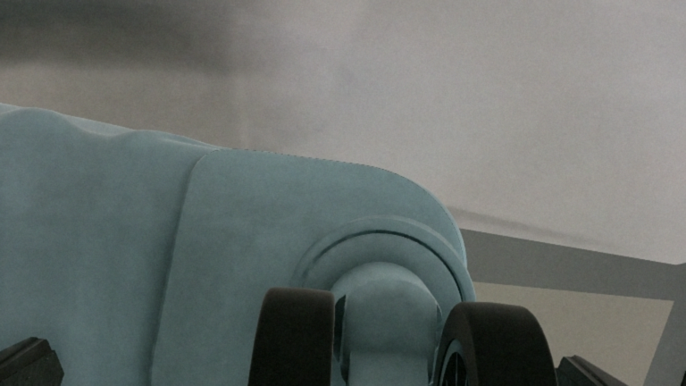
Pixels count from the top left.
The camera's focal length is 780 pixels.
The surface at (588, 117) lies at roughly 54.6 cm from the camera.
The surface at (363, 326) lies at roughly 13.9 cm from the camera.
The surface at (359, 16) lies at roughly 42.9 cm from the camera.
